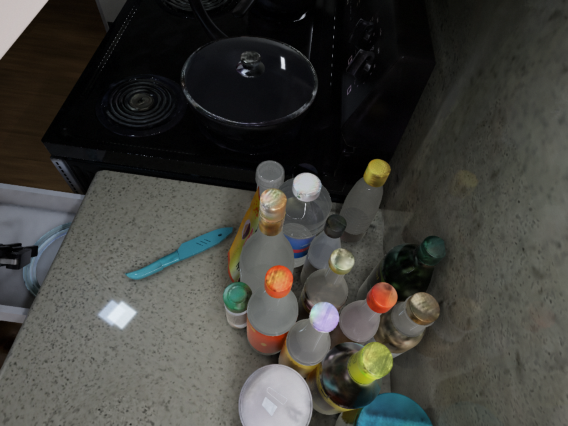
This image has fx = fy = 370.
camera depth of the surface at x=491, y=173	14.7 in
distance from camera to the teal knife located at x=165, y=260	25.3 in
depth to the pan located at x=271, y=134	27.6 in
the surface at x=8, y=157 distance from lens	69.8 in
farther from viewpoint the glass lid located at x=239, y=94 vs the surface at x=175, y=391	the glass lid located at x=239, y=94
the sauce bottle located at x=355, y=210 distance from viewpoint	24.2 in
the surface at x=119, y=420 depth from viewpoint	20.6 in
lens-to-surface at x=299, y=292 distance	25.4 in
